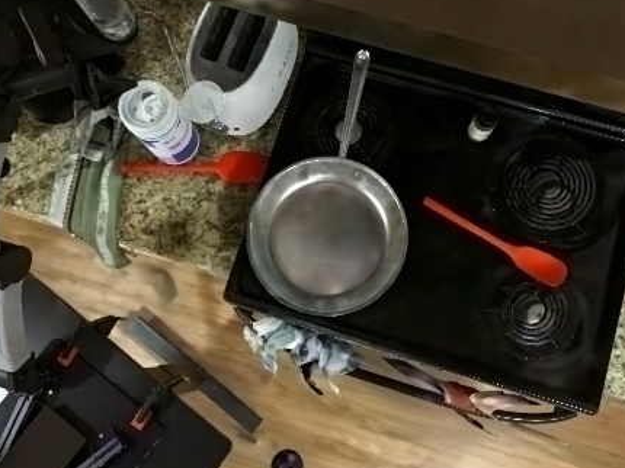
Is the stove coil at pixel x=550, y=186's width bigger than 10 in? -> no
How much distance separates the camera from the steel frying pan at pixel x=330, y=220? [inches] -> 46.5
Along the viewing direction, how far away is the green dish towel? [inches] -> 51.0
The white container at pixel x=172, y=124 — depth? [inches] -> 43.9
